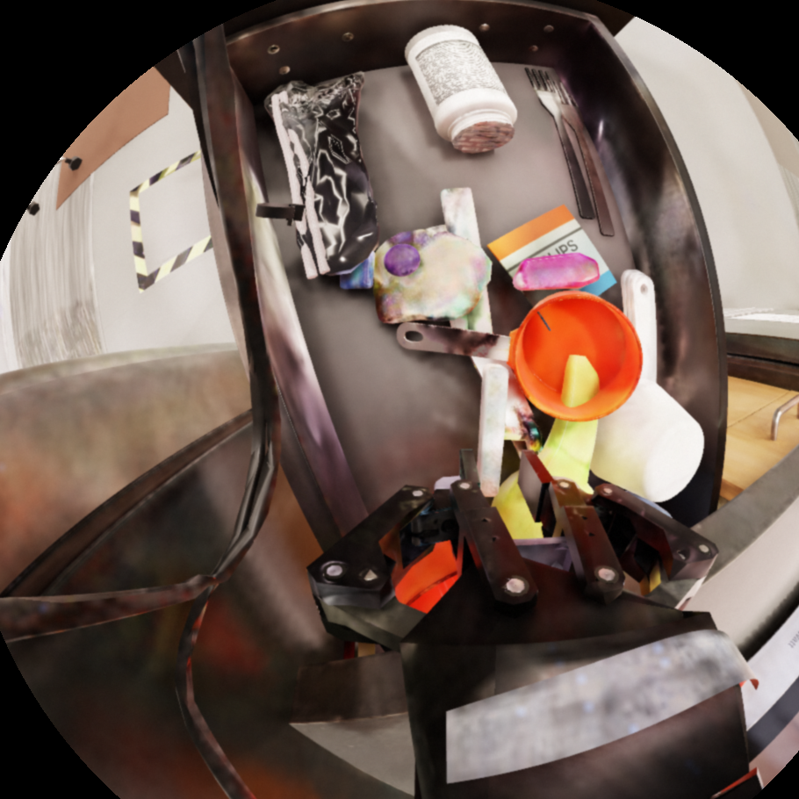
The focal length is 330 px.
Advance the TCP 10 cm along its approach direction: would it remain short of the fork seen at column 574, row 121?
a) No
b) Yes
a
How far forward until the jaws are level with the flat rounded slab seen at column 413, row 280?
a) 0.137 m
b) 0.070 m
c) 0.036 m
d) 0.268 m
c
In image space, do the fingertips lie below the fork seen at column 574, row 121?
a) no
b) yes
b
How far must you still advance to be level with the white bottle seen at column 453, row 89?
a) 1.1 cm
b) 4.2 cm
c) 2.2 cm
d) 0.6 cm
c
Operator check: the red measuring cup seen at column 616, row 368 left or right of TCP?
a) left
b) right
b
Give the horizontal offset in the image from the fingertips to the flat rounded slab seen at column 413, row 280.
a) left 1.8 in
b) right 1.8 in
a
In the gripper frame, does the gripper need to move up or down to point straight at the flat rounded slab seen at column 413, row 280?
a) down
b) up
b
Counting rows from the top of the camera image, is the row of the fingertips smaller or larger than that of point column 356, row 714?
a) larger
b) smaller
b
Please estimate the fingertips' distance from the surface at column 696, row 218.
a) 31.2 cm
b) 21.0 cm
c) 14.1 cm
b
